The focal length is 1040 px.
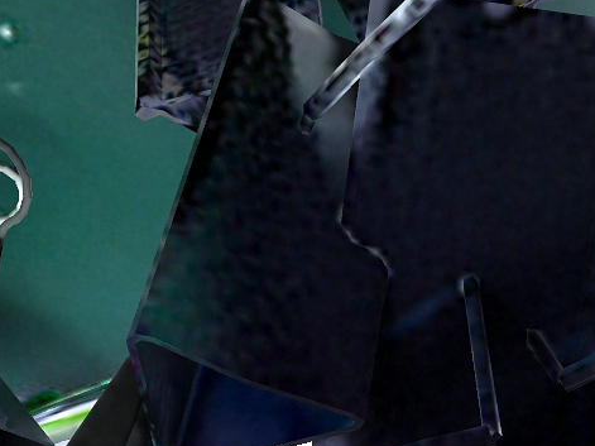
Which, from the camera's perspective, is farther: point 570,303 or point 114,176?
point 114,176

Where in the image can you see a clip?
(464, 215)

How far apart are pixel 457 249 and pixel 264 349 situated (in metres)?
0.025

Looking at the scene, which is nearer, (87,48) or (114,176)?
(87,48)

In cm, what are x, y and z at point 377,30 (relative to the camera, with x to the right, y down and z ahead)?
(0.8, -2.0, 10.9)

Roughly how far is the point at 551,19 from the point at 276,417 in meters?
0.052

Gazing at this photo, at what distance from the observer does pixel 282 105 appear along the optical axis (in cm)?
12.0

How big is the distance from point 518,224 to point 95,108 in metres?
0.152

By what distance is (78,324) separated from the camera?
0.996 feet

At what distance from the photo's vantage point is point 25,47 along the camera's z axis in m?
0.233

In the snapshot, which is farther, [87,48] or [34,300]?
[34,300]

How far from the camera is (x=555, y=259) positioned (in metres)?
0.113

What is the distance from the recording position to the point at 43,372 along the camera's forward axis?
0.321m

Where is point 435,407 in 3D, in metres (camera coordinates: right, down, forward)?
(0.015, 0.020, 0.115)

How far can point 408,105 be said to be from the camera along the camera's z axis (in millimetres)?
112

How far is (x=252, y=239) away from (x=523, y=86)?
0.110ft

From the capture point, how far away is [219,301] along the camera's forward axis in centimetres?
10.2

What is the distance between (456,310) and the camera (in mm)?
114
